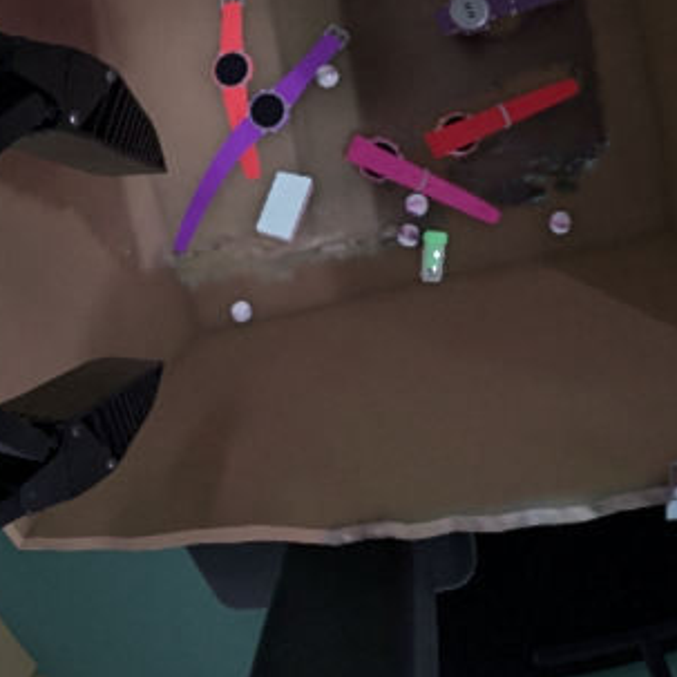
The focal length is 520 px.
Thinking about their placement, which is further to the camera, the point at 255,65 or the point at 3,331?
the point at 255,65

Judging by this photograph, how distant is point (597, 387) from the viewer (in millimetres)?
233

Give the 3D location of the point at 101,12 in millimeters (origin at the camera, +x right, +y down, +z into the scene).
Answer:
(-225, -302, 382)

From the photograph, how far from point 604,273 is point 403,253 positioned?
0.575 ft

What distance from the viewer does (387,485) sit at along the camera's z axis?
0.212 metres

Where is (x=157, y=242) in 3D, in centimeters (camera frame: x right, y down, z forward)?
(-16.7, -8.7, 45.0)

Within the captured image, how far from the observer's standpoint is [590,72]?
0.368 meters

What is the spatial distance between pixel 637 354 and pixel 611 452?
0.264 feet

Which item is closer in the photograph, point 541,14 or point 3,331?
point 3,331

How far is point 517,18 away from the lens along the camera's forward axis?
0.361 metres

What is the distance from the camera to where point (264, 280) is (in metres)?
0.475

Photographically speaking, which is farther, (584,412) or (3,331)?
(3,331)

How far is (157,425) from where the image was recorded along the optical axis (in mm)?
319

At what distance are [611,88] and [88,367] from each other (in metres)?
0.446

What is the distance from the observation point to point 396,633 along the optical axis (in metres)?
0.365

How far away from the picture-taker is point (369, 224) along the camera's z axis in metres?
0.444

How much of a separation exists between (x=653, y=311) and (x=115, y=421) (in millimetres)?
291
